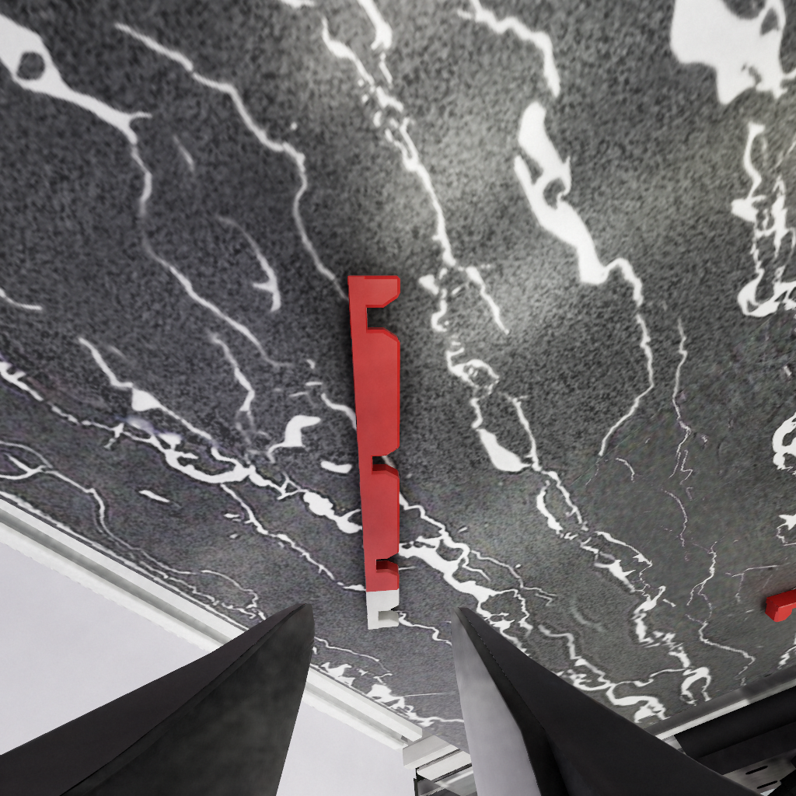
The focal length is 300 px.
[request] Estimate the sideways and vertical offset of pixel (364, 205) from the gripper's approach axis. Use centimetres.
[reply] Move the gripper 0.3 cm left and 10.3 cm up.
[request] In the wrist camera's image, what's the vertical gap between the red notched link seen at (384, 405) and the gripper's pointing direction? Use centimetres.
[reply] Jog 4.5 cm up.
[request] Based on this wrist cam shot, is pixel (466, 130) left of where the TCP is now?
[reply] no
